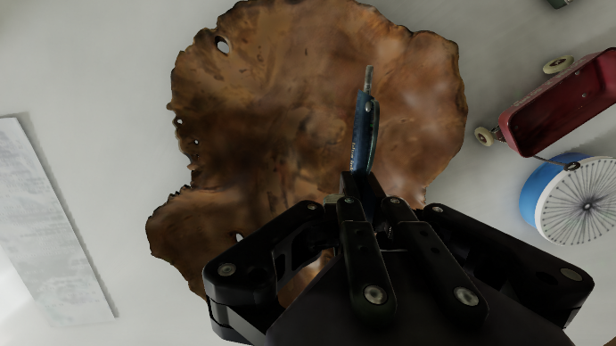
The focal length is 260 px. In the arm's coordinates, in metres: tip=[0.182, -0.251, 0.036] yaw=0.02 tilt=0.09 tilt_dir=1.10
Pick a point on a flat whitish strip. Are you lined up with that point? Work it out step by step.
Flat whitish strip: at (9, 157)
Spot straight below the gripper: (335, 149)
Error right in the picture ≈ -0.306 m
Error up in the picture ≈ -0.019 m
Picture right, in the arm's axes = (cos(yaw), sin(yaw)) = (cos(0.02), sin(0.02)) = (1.000, 0.020)
Picture up, in the arm's axes = (-sin(yaw), cos(yaw)) = (-0.020, 1.000)
Move = error right × picture right + error up × picture up = -0.306 × (1.000, 0.020) + (-0.019) × (-0.020, 1.000) = (-0.306, -0.025) m
Goal = tip + move = (0.182, -0.251) + (-0.306, -0.025) = (-0.124, -0.276) m
Distance to move = √((-0.306)² + (-0.025)²) = 0.307 m
Lined up (within 0.02 m)? 0.307 ≥ 0.02, so no
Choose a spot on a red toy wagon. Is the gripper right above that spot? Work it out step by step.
Red toy wagon: at (603, 87)
Spot straight below the gripper: (335, 149)
Error right in the picture ≈ 0.238 m
Error up in the picture ≈ 0.068 m
Picture right, in the arm's axes = (cos(yaw), sin(yaw)) = (cos(0.02), sin(0.02)) = (1.000, 0.020)
Picture up, in the arm's axes = (-sin(yaw), cos(yaw)) = (-0.020, 1.000)
Move = error right × picture right + error up × picture up = 0.238 × (1.000, 0.020) + 0.068 × (-0.020, 1.000) = (0.237, 0.073) m
Goal = tip + move = (0.182, -0.251) + (0.237, 0.073) = (0.419, -0.178) m
Distance to move = √(0.237² + 0.073²) = 0.248 m
Lined up (within 0.02 m)? 0.248 ≥ 0.02, so no
